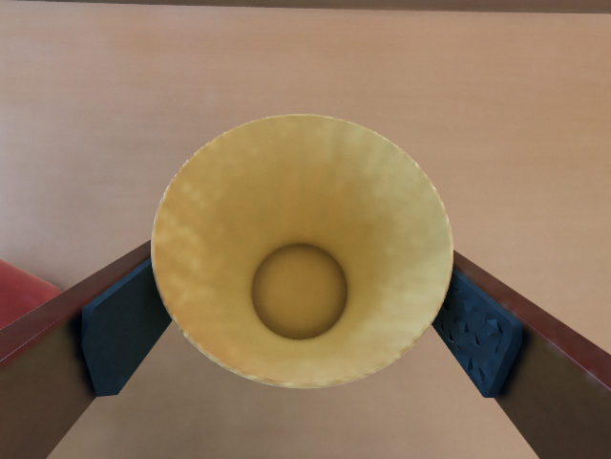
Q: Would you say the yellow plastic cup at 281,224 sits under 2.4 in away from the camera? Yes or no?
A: No
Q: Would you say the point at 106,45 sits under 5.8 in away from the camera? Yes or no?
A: No
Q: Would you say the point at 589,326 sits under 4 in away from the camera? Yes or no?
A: No
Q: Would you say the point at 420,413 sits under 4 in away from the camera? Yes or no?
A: No
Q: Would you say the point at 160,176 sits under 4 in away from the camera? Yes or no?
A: No
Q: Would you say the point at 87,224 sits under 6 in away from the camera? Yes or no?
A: No
